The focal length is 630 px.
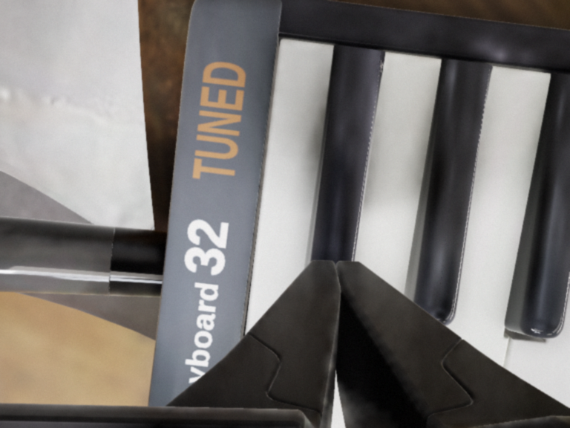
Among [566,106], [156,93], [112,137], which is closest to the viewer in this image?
[566,106]

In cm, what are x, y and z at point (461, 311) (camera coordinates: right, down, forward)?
(3.7, 2.1, 13.3)

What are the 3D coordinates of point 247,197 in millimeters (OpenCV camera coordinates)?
(-8, -3, 131)

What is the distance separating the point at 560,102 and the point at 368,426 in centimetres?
7.9

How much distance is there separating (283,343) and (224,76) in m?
0.07

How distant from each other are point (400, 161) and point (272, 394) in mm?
76

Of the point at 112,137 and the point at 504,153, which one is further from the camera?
the point at 112,137

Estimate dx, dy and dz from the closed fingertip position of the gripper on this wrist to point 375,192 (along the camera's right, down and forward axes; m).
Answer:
(0.010, -0.018, 0.017)

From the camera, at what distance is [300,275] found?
99mm

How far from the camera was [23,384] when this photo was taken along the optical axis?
1.19m

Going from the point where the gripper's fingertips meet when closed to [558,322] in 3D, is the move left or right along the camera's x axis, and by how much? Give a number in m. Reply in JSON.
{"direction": "right", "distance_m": 0.046}

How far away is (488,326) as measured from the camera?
0.13 m

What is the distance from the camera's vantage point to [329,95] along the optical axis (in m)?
0.12

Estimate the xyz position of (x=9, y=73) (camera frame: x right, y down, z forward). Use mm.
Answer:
(-207, -105, 471)

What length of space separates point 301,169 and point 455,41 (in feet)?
0.13

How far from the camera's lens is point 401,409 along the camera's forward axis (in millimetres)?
67

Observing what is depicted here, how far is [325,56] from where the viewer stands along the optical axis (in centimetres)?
12.5

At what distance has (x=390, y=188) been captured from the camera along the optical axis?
0.13 m

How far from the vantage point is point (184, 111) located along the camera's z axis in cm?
13.0

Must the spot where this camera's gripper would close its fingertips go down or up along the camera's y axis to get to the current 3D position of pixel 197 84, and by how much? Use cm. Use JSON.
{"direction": "up", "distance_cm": 4.0}

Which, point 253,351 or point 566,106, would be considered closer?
point 253,351

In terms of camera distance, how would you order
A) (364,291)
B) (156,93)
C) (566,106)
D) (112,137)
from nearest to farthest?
1. (364,291)
2. (566,106)
3. (156,93)
4. (112,137)

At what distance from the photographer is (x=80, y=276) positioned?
0.14 metres

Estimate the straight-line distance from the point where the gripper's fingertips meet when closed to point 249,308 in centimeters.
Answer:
2.7

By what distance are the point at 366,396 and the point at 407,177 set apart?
57 millimetres

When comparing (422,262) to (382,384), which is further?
(422,262)
